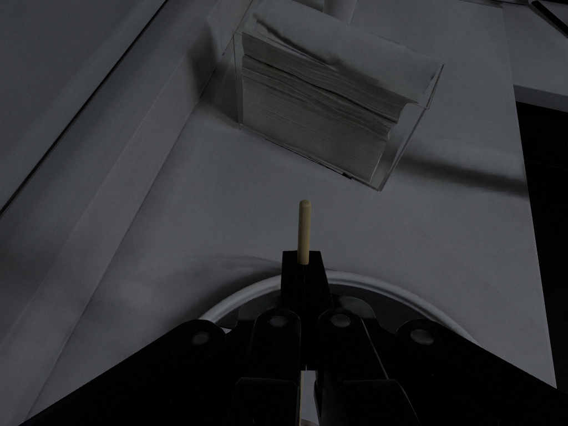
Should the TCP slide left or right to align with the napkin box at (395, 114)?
right
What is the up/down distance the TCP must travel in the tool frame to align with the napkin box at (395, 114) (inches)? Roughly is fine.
1 inch up
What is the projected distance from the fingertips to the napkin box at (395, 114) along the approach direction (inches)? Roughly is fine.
13 inches
